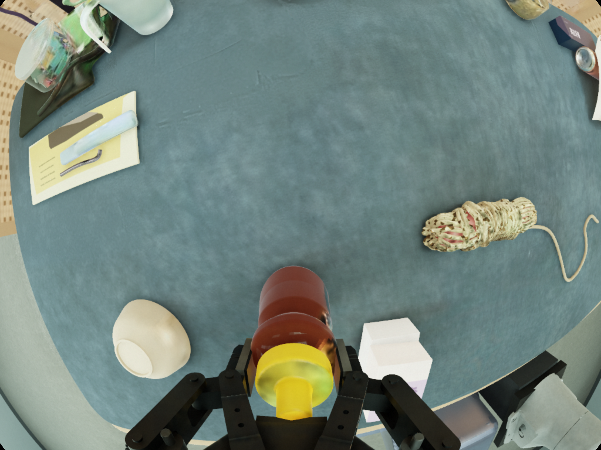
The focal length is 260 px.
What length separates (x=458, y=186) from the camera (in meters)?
0.260

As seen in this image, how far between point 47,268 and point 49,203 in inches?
4.35

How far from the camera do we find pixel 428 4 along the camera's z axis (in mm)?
226

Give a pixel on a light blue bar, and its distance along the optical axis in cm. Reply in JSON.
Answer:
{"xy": [105, 129], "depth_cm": 23.3}

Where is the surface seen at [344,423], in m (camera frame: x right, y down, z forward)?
(0.018, 0.079, 0.079)

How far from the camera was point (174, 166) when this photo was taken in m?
0.255

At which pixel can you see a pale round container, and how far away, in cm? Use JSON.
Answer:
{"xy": [144, 350], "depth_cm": 22.7}

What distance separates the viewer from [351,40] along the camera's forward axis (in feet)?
0.778

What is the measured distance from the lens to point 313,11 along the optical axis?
0.758 ft

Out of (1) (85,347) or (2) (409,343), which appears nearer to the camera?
(2) (409,343)

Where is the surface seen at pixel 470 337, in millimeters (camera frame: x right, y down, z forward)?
(245, 162, 288)

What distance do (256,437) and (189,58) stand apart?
1.121ft

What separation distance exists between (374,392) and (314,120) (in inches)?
9.52

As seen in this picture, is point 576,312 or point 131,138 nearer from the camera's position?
point 131,138

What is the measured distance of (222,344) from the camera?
284 mm

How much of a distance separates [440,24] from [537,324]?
1.662 feet

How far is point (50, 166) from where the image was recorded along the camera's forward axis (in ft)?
0.807

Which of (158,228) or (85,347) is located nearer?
(158,228)

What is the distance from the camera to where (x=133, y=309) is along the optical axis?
257 mm
